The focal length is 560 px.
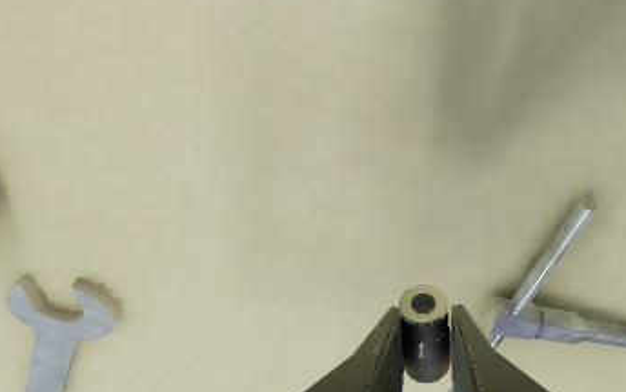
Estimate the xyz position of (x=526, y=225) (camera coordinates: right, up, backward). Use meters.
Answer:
(0.072, -0.010, -0.177)

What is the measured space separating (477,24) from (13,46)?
4.75 inches

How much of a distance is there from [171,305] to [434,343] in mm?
135

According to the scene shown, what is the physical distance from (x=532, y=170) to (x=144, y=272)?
0.481ft

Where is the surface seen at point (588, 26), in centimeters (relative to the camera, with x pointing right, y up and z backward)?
(6.9, 4.2, -12.5)

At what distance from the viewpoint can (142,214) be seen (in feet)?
0.67

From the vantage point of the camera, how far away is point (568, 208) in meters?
0.17

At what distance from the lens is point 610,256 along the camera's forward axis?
18.0cm

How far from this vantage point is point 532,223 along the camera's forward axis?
0.577 feet

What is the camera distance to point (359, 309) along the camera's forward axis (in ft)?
0.74

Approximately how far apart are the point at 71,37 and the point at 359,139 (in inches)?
3.07

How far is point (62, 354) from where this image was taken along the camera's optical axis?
27.0 centimetres

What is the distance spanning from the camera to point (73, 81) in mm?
170

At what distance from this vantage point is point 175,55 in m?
0.16
